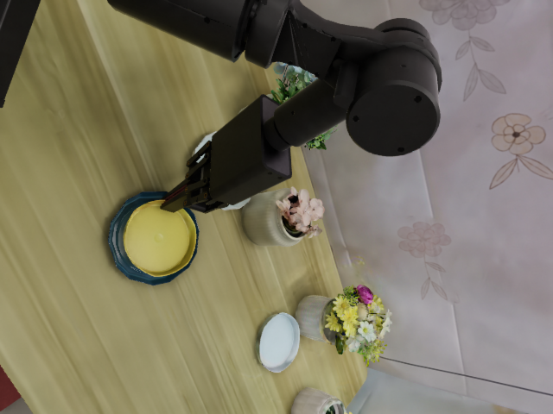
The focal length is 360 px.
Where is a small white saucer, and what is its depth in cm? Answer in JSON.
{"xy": [274, 347], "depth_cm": 69.2}
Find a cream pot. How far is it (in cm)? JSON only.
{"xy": [291, 220], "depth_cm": 58.5}
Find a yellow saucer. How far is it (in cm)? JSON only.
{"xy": [162, 247], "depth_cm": 52.2}
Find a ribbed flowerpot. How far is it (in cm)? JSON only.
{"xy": [327, 312], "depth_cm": 71.3}
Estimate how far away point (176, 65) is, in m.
0.584
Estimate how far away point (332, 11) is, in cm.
63.4
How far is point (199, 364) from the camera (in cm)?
58.0
